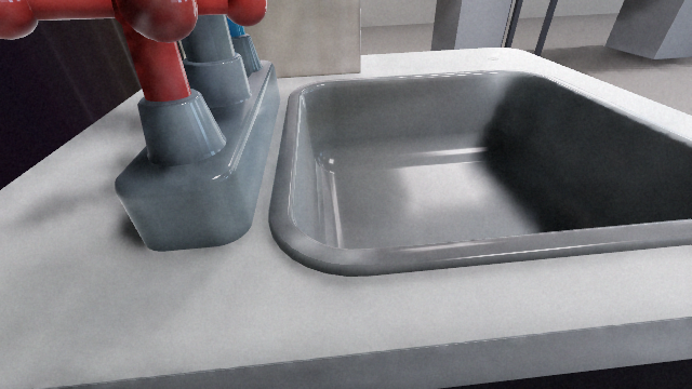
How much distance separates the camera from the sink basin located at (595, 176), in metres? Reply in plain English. Maybe 0.162 metres.
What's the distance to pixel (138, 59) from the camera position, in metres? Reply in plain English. Somewhere near 0.074 metres.
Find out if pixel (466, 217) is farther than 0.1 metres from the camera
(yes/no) Yes.
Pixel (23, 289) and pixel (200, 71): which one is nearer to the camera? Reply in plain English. Pixel (23, 289) is nearer.
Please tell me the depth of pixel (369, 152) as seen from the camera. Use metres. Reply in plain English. It's about 0.229 metres away.
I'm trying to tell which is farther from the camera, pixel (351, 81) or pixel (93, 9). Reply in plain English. Pixel (351, 81), by depth.
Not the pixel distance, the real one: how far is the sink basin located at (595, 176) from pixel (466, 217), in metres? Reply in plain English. approx 0.068 metres
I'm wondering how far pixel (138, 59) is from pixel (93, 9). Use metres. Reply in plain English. Estimated: 0.012 metres.
